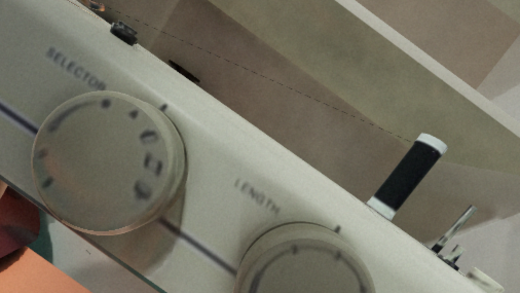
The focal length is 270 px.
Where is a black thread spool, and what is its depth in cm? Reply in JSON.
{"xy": [419, 168], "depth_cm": 16.7}
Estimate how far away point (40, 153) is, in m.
0.079
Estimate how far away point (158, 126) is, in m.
0.080
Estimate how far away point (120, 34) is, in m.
0.115
